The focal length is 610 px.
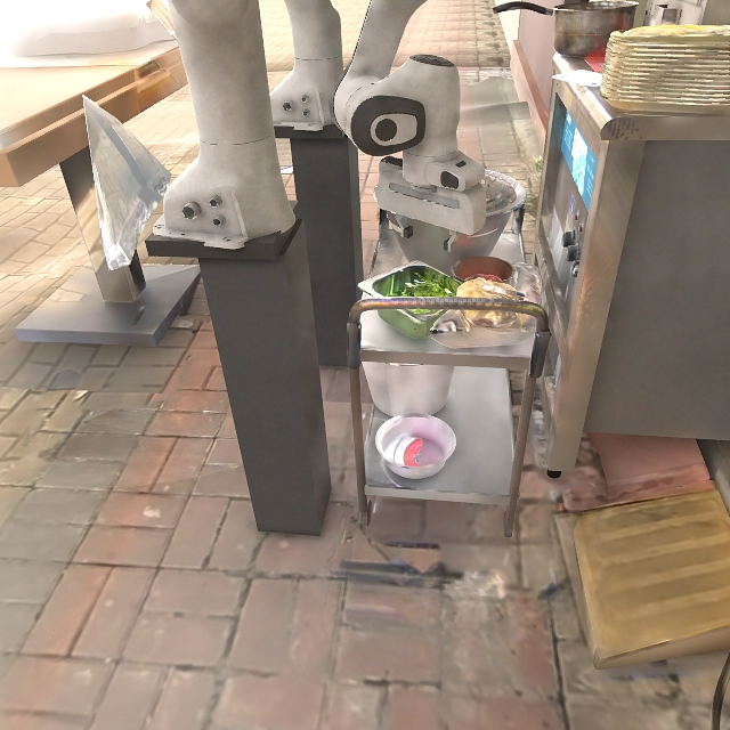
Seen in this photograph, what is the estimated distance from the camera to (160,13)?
1.584m

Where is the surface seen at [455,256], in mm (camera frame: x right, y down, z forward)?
(178, -214, 1198)

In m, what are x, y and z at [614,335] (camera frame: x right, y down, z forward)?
(0.466, -0.054, 1.143)

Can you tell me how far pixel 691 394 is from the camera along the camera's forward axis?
119.6cm

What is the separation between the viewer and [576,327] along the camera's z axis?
1128 mm

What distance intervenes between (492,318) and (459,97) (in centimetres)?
33.6

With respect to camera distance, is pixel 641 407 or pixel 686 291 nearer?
pixel 686 291

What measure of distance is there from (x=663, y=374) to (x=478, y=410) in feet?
1.376

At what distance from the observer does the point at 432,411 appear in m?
1.428

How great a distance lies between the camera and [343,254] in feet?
5.279

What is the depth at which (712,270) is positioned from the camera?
104.3 centimetres

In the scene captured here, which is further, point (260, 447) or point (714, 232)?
point (260, 447)

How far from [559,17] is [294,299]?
0.884 m

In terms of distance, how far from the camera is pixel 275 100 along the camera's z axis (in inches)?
55.76

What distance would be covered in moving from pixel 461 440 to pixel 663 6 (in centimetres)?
92.8

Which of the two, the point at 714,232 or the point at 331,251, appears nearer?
the point at 714,232

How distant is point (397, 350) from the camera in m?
1.050
